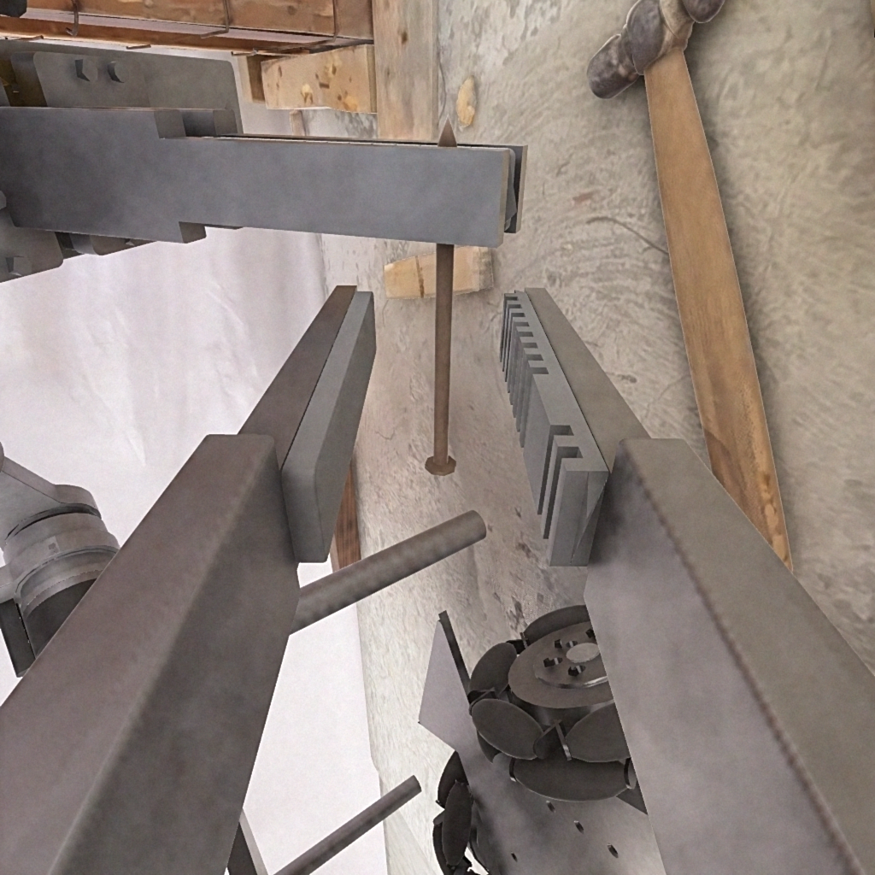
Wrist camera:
Right now, the small wood chip is 41.4 cm from the gripper tips.
Compared with the fingertips, the wooden handled hammer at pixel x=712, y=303 sits off to the side by 15.1 cm right.
Taken left-right from the claw, the spot at pixel x=507, y=654 is located 5.3 cm right.
The separation between the fingertips and the spot at pixel x=615, y=850 measures 36.9 cm.
The forward offset of the wooden handled hammer from the gripper's fingertips along the tool axis is 19.7 cm.
Horizontally, the spot at pixel x=492, y=678 is offset from the gripper to the right.
